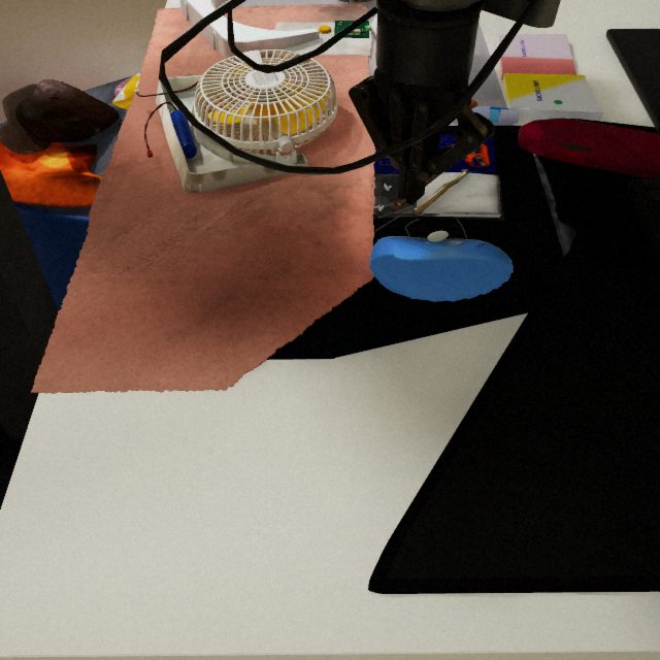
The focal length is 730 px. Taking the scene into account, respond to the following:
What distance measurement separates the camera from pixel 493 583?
1.590 ft

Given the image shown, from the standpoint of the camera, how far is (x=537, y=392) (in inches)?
23.22

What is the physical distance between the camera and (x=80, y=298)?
26.25 inches

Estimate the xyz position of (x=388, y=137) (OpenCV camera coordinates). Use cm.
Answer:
(5.0, -16.5, 63.1)

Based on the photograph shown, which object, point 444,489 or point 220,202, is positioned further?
point 220,202

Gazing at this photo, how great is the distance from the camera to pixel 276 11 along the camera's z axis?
3.425 ft

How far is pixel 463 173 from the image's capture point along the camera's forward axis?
76.8cm

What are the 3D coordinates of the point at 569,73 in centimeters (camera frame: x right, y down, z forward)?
(29.6, -31.6, 90.7)

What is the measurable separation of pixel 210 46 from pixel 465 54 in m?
0.538

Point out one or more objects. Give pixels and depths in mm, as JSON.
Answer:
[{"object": "white fan", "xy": [269, 99], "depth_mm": 785}, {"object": "blue computer mouse", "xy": [406, 269], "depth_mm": 663}, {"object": "pink towel", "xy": [160, 327], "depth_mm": 643}, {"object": "dark red case", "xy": [564, 140], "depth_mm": 801}]

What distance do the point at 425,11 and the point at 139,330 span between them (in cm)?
34.6

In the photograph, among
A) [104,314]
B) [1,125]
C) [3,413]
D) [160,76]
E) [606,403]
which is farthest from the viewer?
[1,125]

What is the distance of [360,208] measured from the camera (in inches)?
29.25

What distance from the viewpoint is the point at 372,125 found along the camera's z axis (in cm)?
62.6

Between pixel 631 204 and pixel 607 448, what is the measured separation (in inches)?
12.05

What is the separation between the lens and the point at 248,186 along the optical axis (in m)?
0.773

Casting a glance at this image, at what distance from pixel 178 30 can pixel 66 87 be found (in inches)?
22.71

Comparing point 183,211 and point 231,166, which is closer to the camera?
point 183,211
